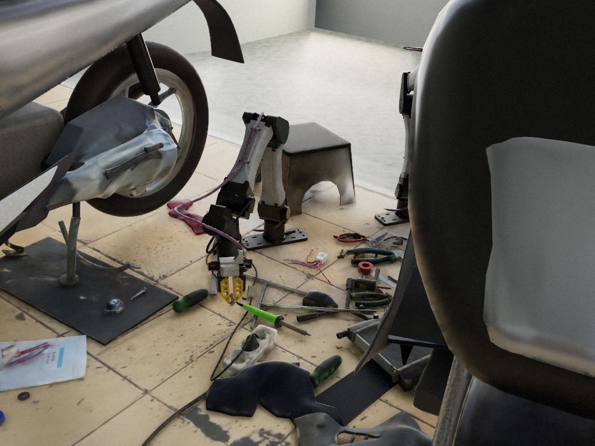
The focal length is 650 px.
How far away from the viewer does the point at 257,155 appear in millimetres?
1602

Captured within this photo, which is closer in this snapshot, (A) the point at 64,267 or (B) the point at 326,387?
(B) the point at 326,387

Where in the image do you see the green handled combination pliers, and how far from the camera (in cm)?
(389, 254), 188.5 cm

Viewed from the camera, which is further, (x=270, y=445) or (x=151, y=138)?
(x=151, y=138)

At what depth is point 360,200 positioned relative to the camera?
222.9cm

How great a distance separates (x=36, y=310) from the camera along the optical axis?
1.582 metres

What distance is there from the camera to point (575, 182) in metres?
0.512

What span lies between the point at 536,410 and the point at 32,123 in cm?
132.4

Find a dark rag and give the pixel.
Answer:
(283,380)

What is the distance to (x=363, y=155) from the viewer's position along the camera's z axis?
111.04 inches

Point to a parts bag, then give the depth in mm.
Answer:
[23, 366], 1393 mm

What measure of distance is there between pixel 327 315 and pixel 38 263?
796mm

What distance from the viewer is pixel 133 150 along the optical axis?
162.2 cm

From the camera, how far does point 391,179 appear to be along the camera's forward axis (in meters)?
2.553

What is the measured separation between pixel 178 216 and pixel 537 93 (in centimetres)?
159.5

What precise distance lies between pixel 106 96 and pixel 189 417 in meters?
0.862

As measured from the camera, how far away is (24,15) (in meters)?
1.349

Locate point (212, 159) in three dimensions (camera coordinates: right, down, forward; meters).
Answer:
(-0.326, -0.244, 2.487)

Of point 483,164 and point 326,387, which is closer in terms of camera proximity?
point 483,164

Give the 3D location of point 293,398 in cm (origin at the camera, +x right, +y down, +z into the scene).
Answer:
(-0.9, 35.9, 132.8)
